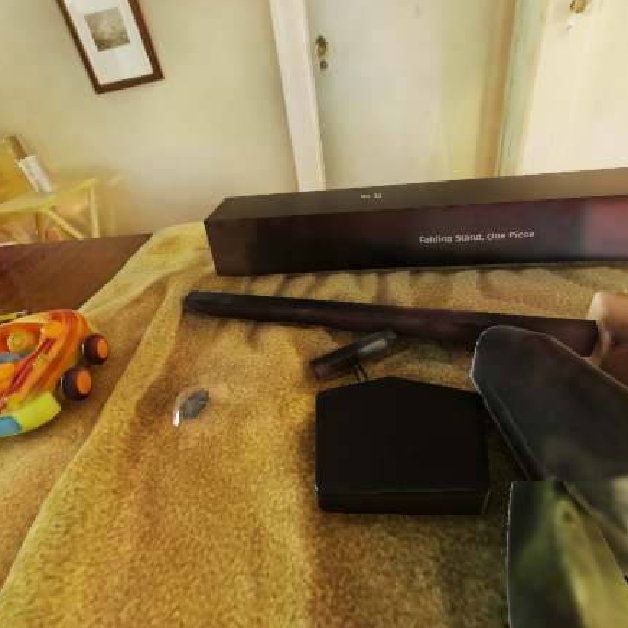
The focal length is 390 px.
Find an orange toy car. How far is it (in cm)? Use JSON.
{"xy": [23, 397], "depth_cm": 29.1}
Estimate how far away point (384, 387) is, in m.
0.250
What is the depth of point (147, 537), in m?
0.221
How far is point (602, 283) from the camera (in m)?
0.340
